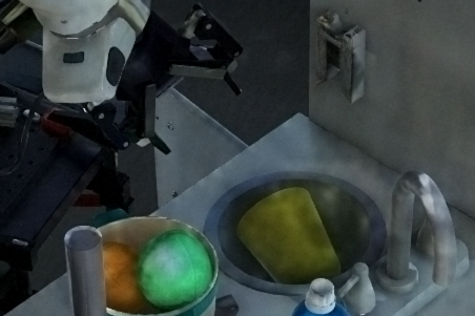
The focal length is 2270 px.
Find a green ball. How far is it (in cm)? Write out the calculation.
Location: (186, 264)
Endpoints: (139, 286), (206, 252)
Apparent size = √((206 − 139)² + (286 − 252)²) = 75 px
True size ≈ 6.2 cm
Depth = focal length × true size / apparent size = 2270 × 6.2 / 75 = 187.7 cm
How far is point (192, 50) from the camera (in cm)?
205.1
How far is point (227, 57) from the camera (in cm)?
205.8
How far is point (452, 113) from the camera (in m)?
2.032
